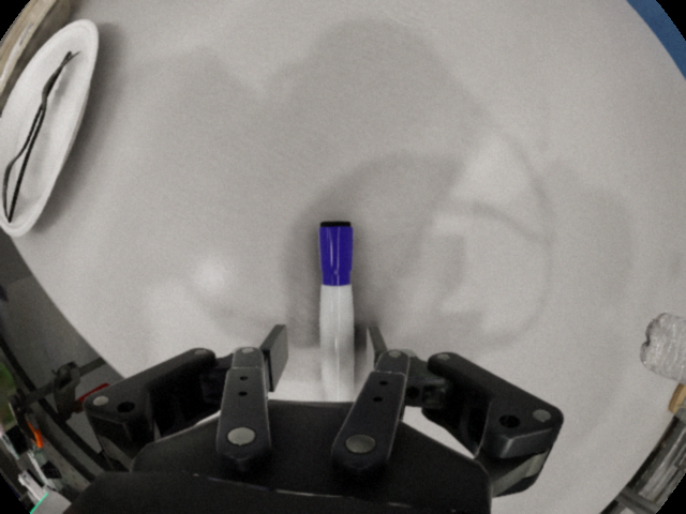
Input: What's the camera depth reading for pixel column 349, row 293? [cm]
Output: About 14.4 centimetres
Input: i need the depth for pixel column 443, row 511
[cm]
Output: About 1.9 centimetres
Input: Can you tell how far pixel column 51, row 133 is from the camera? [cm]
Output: About 14.4 centimetres
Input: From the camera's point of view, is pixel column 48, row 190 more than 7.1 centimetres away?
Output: Yes
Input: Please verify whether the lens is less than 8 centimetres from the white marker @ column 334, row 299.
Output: No
